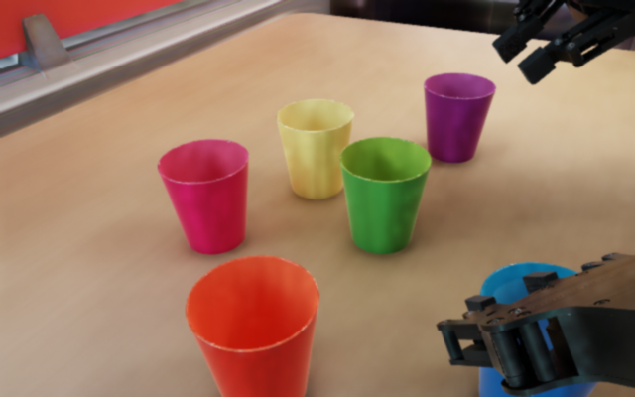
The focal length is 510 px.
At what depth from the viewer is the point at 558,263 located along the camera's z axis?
0.426 meters

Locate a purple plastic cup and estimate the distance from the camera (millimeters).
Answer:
(444, 107), 526 millimeters

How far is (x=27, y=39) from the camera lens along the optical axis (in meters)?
0.704

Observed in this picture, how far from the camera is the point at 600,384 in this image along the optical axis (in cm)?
32.8

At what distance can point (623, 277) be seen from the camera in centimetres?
17.5

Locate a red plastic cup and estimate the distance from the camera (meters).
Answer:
(241, 300), 0.328 meters

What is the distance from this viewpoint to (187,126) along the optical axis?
0.669 meters

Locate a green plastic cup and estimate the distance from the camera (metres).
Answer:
(381, 211), 0.407 metres

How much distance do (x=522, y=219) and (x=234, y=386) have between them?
319mm

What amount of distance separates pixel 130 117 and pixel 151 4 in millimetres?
286

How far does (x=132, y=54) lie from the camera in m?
0.830

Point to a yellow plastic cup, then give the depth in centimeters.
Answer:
(316, 121), 53.2 centimeters

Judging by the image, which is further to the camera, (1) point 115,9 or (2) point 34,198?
(1) point 115,9

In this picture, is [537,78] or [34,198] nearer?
[537,78]

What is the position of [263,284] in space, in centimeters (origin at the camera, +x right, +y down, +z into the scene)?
(-3.4, 5.5, 32.6)

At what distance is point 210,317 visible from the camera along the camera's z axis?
0.312 metres

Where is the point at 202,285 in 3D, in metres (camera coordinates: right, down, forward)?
(-0.068, 0.051, 0.303)

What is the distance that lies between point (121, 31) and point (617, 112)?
30.40 inches

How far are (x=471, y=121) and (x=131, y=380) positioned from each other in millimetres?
398

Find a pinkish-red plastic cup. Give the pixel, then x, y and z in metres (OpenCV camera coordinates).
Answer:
(216, 209), at (-0.082, 0.009, 0.414)

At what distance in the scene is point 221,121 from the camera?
67.9cm

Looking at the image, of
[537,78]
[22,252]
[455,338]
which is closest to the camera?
[455,338]
